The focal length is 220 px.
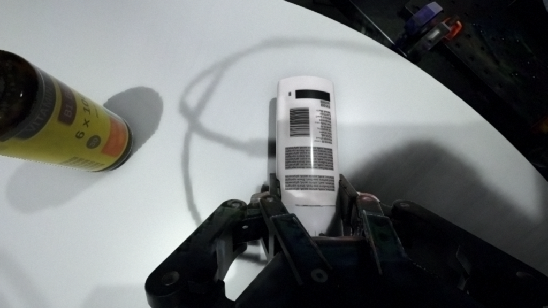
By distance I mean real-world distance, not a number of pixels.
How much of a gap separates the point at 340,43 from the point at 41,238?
0.958 ft

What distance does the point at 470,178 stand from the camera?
182mm

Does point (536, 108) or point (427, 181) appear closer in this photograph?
point (427, 181)

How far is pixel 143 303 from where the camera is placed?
153mm

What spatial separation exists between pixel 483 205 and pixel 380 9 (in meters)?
0.290

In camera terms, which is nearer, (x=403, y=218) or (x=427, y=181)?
(x=403, y=218)

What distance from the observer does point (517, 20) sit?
31.5 centimetres

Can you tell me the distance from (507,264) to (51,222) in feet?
0.873

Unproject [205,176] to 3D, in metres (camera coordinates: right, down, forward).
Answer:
(-0.055, 0.018, 0.175)

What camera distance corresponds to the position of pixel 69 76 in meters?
0.191

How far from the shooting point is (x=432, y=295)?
7.0cm

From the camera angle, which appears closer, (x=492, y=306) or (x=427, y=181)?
(x=492, y=306)

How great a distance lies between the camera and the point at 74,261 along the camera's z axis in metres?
0.158

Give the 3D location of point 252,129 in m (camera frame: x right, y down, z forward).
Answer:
(-0.018, -0.021, 0.185)

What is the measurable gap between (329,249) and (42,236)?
0.208 meters

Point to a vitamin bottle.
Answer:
(55,128)

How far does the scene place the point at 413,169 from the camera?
0.182 meters

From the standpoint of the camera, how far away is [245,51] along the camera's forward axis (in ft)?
0.665

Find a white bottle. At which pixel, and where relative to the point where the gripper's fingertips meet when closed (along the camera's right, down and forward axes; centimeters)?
[306, 152], offset (-0.1, -2.5, -2.0)
